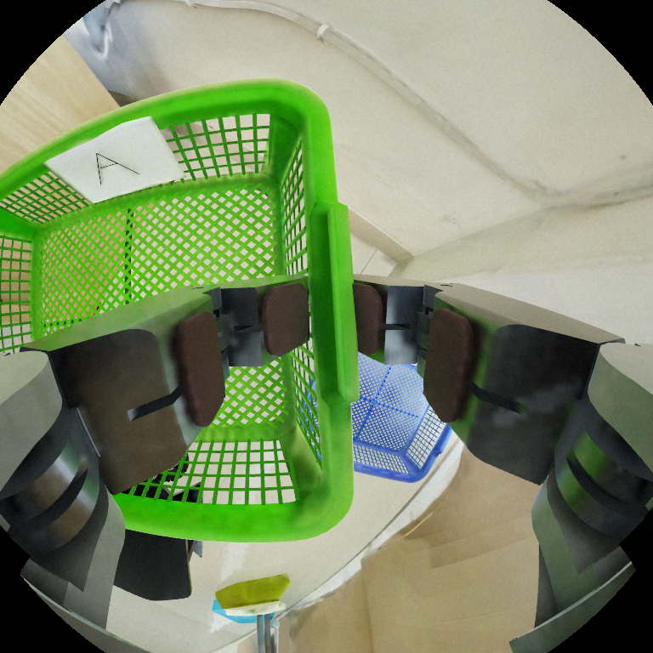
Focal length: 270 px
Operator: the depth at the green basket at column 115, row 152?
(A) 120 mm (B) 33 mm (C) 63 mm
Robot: A
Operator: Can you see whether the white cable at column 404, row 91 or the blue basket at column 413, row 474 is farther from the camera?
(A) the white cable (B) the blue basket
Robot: B
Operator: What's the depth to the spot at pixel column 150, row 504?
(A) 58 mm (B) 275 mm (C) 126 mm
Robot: C
